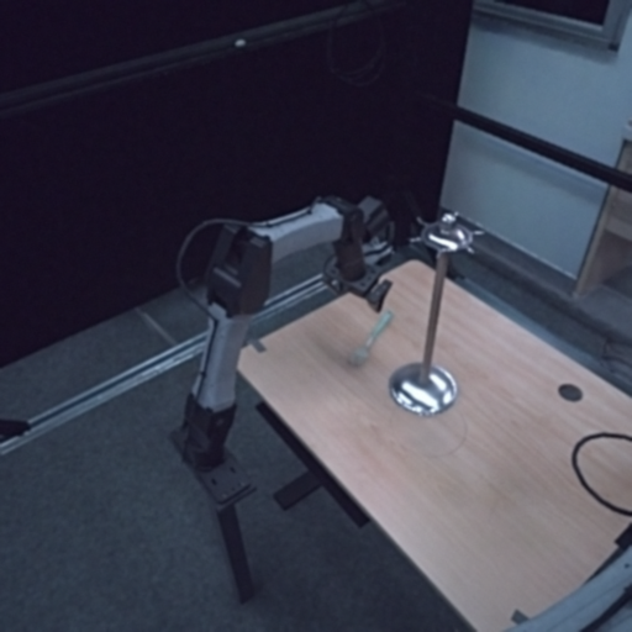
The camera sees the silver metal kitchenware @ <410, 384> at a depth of 4.0 ft.
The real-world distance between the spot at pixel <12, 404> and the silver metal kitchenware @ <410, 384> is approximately 5.0 ft.
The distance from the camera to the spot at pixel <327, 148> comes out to 8.2 ft.
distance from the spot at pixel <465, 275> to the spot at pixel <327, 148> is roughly 2.7 ft
